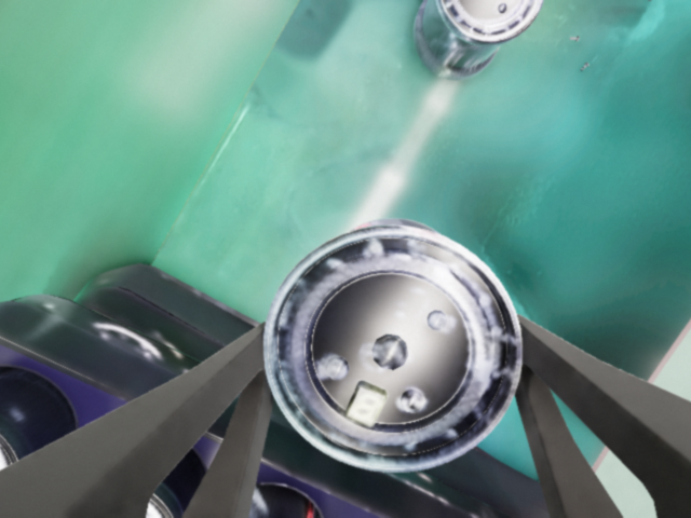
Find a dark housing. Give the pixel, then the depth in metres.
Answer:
(397, 345), 0.102 metres

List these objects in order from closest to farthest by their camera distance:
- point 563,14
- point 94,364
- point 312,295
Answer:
point 312,295, point 94,364, point 563,14

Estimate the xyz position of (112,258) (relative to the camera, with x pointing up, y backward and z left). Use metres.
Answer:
(0.000, -0.316, 0.189)

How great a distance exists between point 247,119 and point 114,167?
4.42 inches

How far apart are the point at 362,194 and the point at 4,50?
0.940 feet

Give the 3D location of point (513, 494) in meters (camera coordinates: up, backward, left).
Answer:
(-0.211, -0.318, -0.150)

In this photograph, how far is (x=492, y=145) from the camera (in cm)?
30.6

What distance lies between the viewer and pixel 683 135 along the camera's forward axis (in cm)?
30.8

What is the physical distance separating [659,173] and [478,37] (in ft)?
0.74

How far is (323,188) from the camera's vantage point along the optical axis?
30.8 cm

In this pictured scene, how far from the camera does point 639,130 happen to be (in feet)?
1.01

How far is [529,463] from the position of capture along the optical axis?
34.7 centimetres

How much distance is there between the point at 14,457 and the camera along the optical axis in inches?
7.19

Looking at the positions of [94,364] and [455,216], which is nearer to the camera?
[94,364]

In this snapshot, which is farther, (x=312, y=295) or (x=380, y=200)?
(x=380, y=200)

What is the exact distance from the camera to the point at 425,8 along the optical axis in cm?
26.8

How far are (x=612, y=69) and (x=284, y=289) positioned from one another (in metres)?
0.36

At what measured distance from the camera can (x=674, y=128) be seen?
30.7 centimetres
